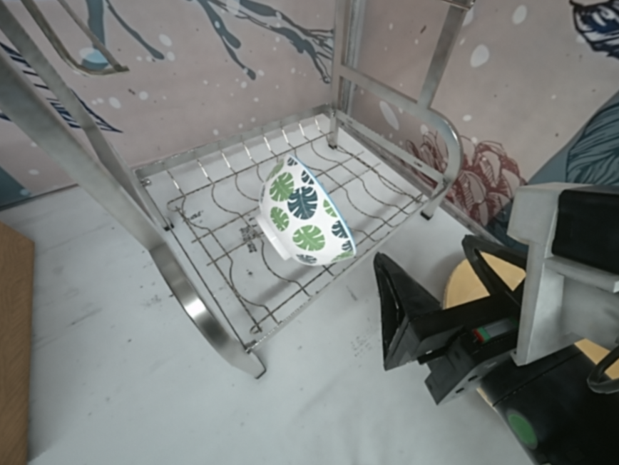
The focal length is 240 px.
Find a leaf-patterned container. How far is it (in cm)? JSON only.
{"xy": [299, 196], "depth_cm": 18.9}
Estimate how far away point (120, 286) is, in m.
0.28
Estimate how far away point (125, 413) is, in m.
0.21
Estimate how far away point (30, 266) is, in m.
0.28
